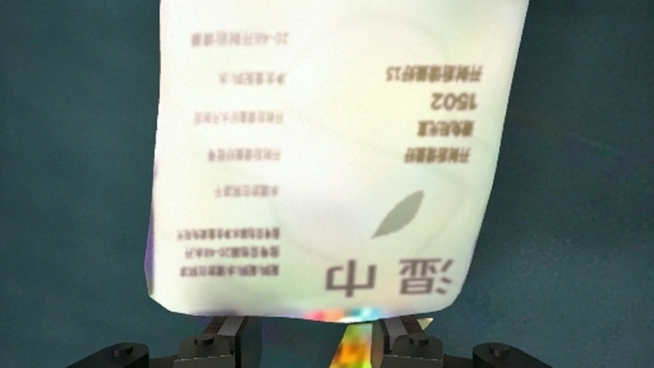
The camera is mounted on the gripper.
1. Where do I need to move, side to side and up and down, to be pointing at point x=79, y=175 in cm? Number only. Count right and down as positive.
-8.4, -5.1
2. How far is it, along the gripper's heading, from the fingertips to point x=275, y=340 in cm? Number only.
3.0
3. What lateral correction lines the TCP up with point x=275, y=340 in cm? Number only. Count right as positive.
-1.6
4. left or right of the gripper, point x=95, y=212?
left
5. Along the approach axis only, how far from the fingertips to point x=79, y=175 in cm? Number only.
1.6
6. How far ahead of the fingertips, in the direction they point, is point x=95, y=212 in cm? Number only.
1.9
